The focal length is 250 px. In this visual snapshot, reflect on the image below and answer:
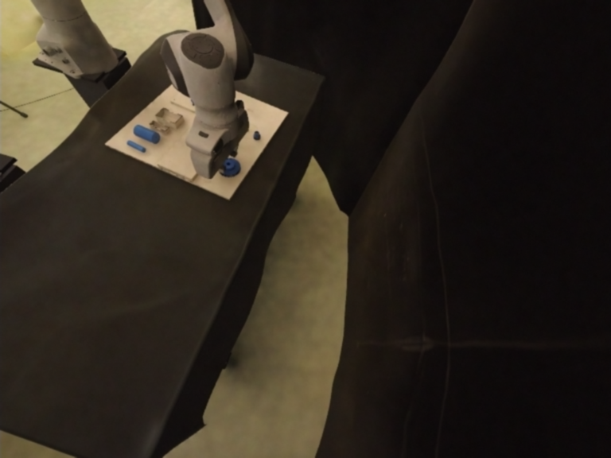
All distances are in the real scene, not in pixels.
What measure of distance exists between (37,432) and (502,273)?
33.41 inches

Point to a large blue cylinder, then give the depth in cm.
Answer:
(150, 137), 67.5 cm

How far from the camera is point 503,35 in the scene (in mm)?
509

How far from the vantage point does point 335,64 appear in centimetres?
122.5

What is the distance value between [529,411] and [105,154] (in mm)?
1021

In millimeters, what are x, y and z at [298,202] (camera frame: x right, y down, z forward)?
(-43, -170, 1565)

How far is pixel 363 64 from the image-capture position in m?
1.067

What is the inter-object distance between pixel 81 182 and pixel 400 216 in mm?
908

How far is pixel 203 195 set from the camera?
66.2cm

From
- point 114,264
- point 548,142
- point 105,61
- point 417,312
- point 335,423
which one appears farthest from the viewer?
point 335,423

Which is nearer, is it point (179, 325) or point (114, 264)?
point (179, 325)

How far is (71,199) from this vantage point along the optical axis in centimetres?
60.8

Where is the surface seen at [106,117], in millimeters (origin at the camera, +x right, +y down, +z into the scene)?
(-591, -331, 728)

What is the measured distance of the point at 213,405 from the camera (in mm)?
1068

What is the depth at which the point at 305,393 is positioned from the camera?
1134 mm

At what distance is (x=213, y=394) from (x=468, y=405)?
3.443ft

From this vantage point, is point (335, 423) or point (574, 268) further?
point (335, 423)

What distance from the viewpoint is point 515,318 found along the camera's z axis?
38.7cm
